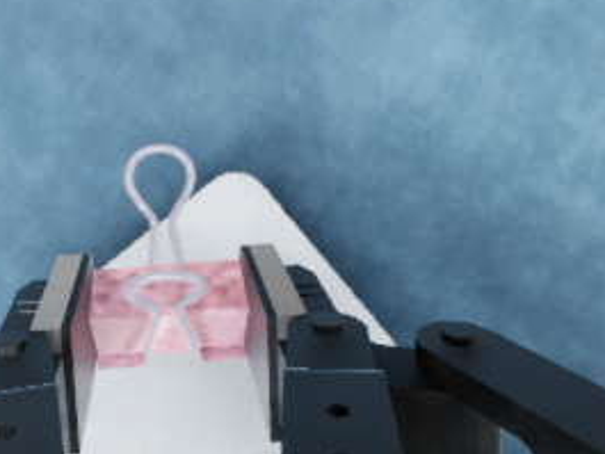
(1) Can you tell me whether the pink binder clip at (170, 311) or the surface at (5, 334) is closer to the camera?
Solution: surface at (5, 334)
(2) Distance from the pink binder clip at (170, 311) to the surface at (368, 377)? (in metres) No need to be exact. Just the number.
Solution: 0.06
(3) What is the depth value of the surface at (460, 395)? (in metres) No need to be exact. Just the number.
Solution: 0.11
(4) What is the distance between the camera and the surface at (204, 304)? (in metres) No need to be exact. Just the number.
Solution: 0.15
